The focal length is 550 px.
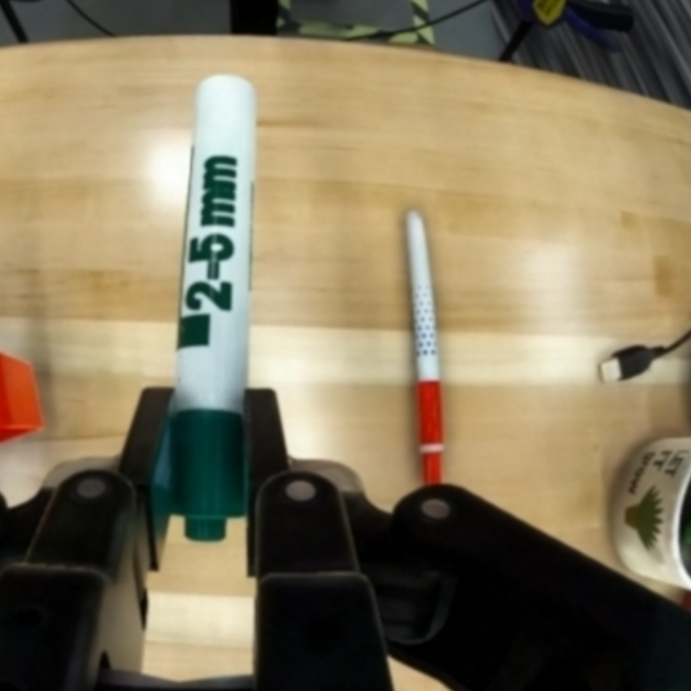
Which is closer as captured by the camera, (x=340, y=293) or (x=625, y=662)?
(x=625, y=662)

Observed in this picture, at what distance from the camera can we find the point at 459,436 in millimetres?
271

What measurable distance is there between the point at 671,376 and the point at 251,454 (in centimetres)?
30.7

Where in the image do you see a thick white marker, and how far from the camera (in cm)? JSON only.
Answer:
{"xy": [205, 297], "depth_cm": 11.8}

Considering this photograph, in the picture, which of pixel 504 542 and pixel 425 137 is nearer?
pixel 504 542

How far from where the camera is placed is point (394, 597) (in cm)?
7.2

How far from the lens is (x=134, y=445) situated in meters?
0.09

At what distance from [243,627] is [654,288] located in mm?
302

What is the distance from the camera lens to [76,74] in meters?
0.26

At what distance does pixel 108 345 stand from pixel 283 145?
0.456ft

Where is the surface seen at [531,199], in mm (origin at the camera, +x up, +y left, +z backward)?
(82, -110, -301)

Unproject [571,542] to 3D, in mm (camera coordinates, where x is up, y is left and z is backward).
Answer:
(-106, -128, -275)

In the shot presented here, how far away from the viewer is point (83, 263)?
249 mm

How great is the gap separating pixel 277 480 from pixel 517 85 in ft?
1.06

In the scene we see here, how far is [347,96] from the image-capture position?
0.29 m

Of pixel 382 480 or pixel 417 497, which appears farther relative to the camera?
pixel 382 480

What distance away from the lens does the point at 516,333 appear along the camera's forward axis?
28.6 cm

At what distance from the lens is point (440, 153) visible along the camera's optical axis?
0.967 feet
